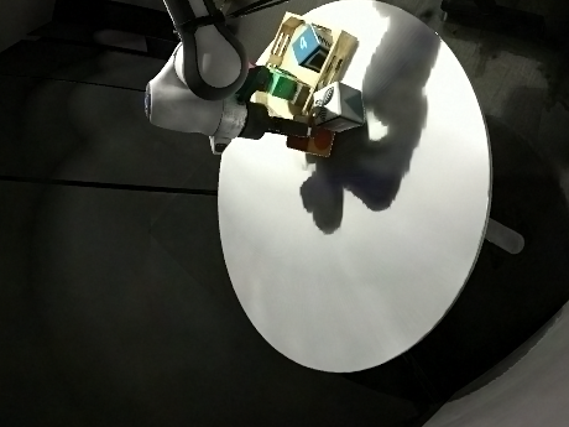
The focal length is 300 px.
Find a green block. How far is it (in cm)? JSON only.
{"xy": [282, 83], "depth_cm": 70.3}
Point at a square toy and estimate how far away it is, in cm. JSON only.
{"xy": [308, 46], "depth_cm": 64.0}
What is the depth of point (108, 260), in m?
1.006
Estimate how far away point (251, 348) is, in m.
0.964
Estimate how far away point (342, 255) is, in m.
0.628
